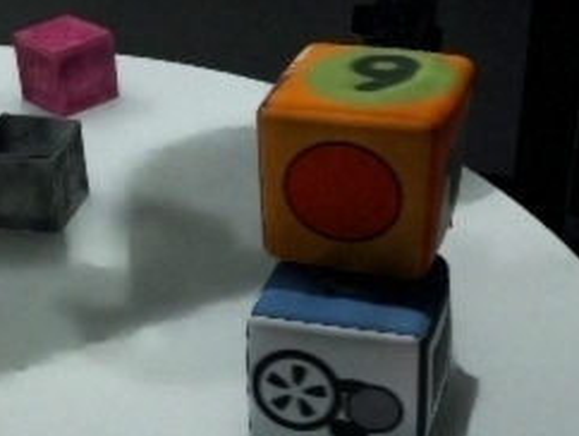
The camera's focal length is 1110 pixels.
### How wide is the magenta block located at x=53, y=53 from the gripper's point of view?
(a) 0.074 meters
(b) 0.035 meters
a

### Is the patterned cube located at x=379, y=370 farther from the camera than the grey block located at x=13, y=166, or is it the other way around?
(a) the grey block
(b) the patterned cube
a

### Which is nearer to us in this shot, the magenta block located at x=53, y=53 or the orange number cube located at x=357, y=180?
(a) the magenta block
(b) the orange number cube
b

